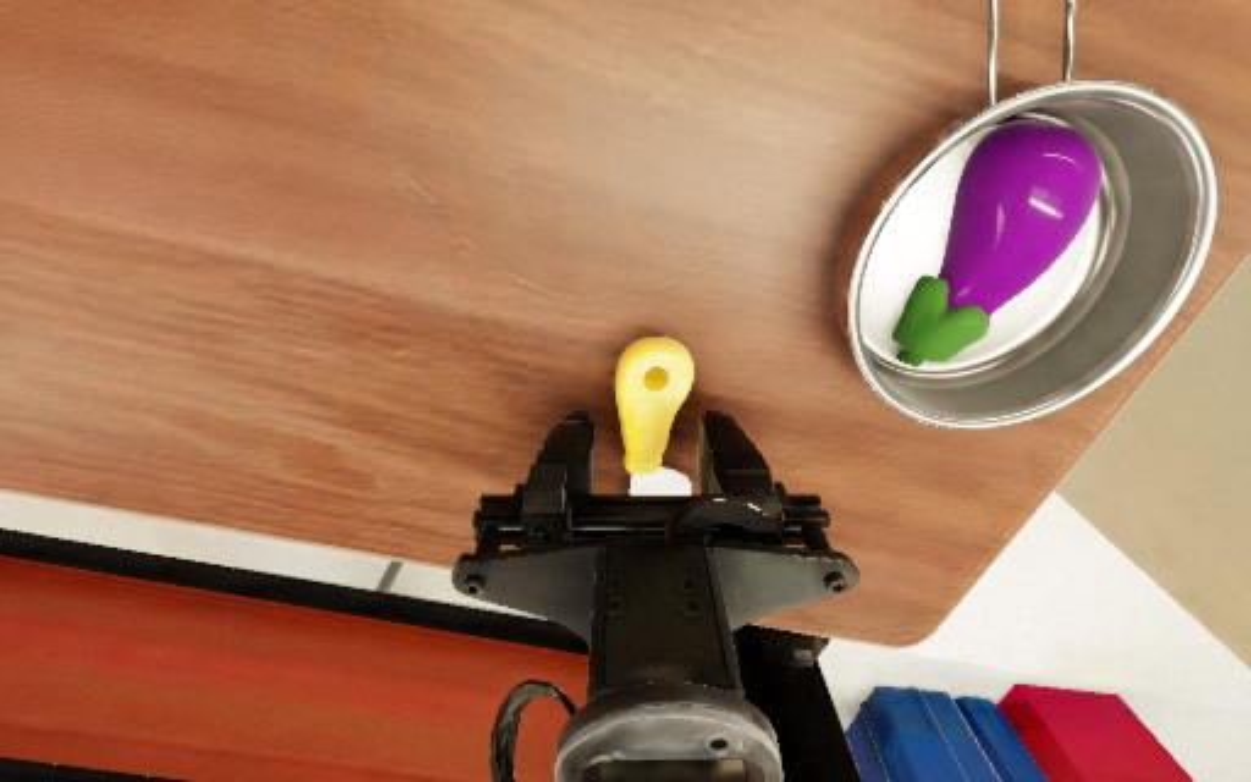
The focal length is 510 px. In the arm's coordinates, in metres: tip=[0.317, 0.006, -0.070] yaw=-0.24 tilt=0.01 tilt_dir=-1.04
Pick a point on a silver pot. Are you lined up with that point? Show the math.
Silver pot: at (1090, 289)
Where the gripper would land: (644, 421)
Error right in the image ~ 0.147 m
Error up in the image ~ 0.051 m
Image right, in the arm's axes = (cos(yaw), sin(yaw)) = (cos(-0.24), sin(-0.24)) = (0.971, -0.238)
Image up, in the arm's axes = (-sin(yaw), cos(yaw)) = (0.238, 0.971)
Move = error right * image right + error up * image up = 0.147 * (0.971, -0.238) + 0.051 * (0.238, 0.971) = (0.155, 0.015) m
Target = tip + move = (0.317, 0.006) + (0.155, 0.015) = (0.472, 0.021) m
Length of the move = sqrt(0.155**2 + 0.015**2) = 0.156 m
Lined up (within 0.02 m)? 0.156 >= 0.02, so no
